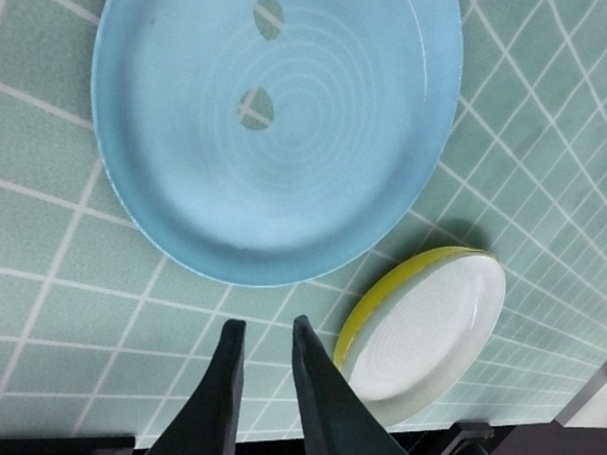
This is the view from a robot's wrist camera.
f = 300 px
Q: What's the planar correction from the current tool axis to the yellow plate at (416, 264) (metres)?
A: Move 0.114m right and 0.035m down.
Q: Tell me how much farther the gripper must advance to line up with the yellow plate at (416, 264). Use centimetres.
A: About 9.8cm, forward only.
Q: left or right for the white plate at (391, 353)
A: For the white plate at (391, 353), it's right.
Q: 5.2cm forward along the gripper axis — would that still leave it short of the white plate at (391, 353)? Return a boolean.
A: true
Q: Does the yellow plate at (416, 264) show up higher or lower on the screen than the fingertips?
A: The yellow plate at (416, 264) is higher in the camera image.
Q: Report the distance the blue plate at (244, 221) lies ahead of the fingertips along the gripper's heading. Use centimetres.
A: Approx. 6.1cm.
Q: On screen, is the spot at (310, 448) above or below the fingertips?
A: In the image, the spot at (310, 448) is below the fingertips.
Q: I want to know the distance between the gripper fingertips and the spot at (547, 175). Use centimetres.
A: Close to 30.6cm.
